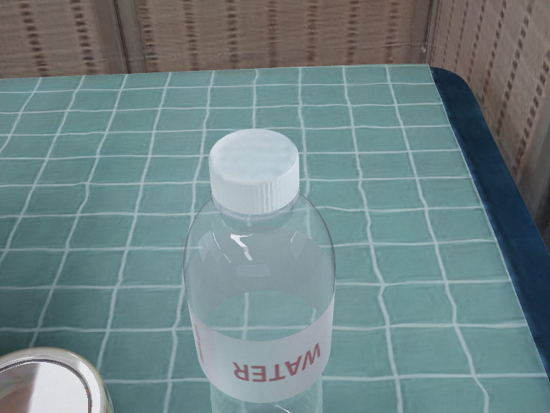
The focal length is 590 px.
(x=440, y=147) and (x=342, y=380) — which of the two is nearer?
(x=342, y=380)

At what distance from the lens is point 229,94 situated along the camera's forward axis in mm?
617

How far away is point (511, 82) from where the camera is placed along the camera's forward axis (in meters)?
0.556

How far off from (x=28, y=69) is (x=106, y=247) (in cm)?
48.5

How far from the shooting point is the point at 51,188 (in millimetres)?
514

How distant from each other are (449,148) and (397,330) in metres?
0.215

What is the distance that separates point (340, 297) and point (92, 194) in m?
0.233

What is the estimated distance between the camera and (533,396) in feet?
1.185

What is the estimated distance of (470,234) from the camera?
0.463 m

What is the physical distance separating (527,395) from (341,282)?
0.460ft

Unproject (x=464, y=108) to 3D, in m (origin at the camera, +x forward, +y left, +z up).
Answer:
(0.597, -0.191, 0.099)

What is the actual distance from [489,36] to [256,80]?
0.249m

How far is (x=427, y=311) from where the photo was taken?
410mm

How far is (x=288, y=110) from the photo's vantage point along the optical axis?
592 mm

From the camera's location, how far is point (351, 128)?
22.44 inches

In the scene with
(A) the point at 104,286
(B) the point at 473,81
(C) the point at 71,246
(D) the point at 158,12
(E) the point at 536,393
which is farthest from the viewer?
(D) the point at 158,12

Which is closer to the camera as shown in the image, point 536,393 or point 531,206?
point 536,393

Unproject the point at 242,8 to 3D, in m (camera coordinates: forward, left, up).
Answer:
(0.832, 0.046, 0.279)

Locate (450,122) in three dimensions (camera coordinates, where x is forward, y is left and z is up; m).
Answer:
(0.579, -0.172, 0.082)

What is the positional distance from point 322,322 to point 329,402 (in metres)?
0.153

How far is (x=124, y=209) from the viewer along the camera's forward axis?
493mm

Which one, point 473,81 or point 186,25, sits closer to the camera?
point 473,81

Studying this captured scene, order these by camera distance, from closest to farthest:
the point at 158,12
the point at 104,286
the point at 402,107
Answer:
the point at 104,286
the point at 402,107
the point at 158,12
